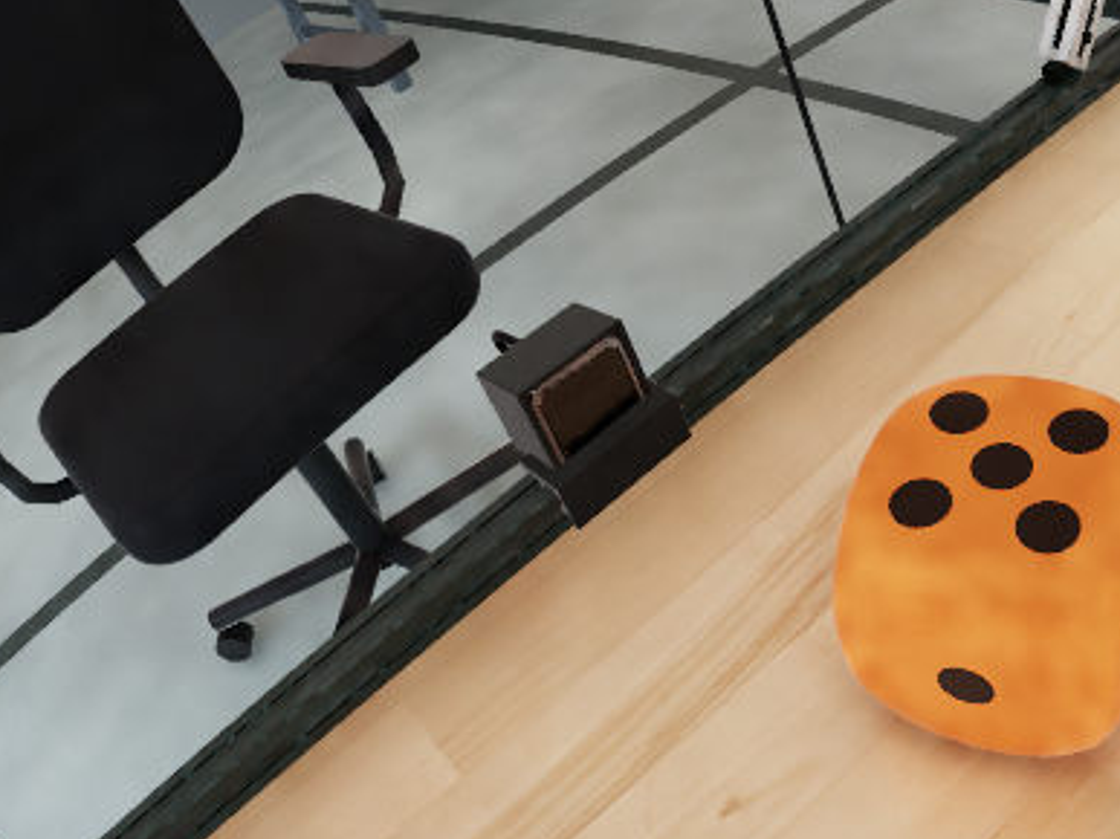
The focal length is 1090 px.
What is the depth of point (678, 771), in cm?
33.4
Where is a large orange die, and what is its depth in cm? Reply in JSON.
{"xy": [939, 580], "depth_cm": 25.2}
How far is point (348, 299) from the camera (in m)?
1.085
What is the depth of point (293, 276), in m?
1.169
